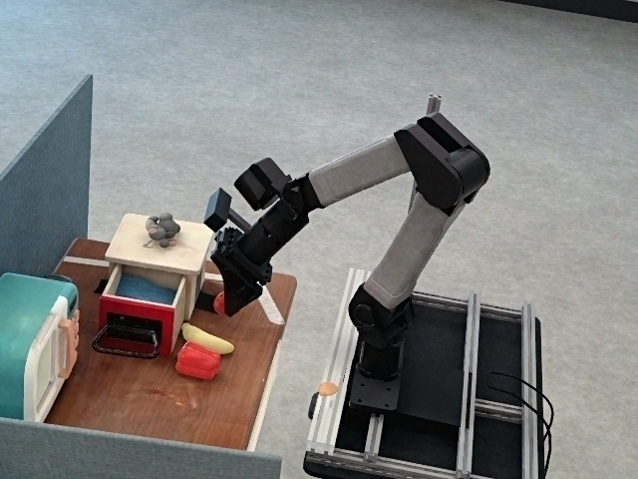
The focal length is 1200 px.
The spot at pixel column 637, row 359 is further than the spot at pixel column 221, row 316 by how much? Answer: 1.28 m.
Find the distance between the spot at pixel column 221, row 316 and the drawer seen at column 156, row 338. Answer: 0.18 m.
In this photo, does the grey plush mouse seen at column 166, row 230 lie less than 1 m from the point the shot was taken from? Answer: No.
